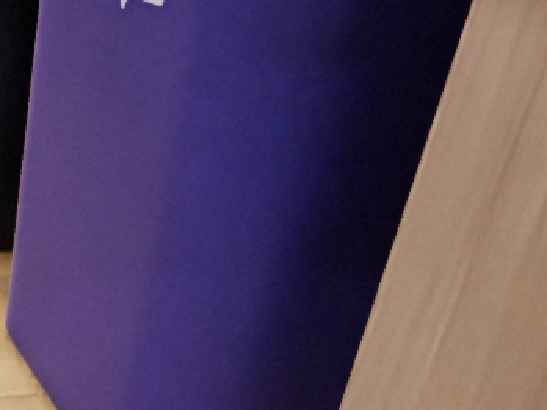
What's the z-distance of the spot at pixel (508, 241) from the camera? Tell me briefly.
Roughly 0.623 m.
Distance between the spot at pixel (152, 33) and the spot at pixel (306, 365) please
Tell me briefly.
approx 0.233 m
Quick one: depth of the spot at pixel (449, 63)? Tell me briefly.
Depth: 0.807 m.
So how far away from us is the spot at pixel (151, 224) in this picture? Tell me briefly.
Depth: 0.850 m.
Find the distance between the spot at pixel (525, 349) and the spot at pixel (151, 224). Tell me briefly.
Roughly 0.305 m in a straight line.
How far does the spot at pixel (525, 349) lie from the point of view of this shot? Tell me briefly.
Roughly 0.614 m.
